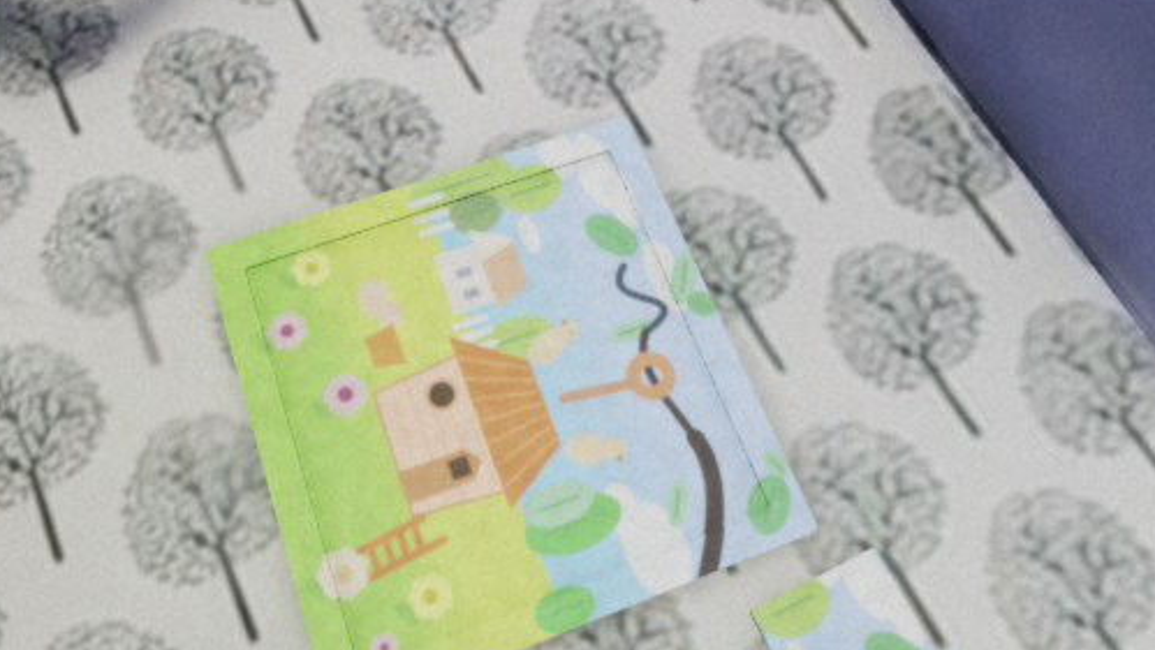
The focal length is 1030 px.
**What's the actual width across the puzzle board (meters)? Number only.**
0.147

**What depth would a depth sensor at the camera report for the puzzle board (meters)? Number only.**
0.318

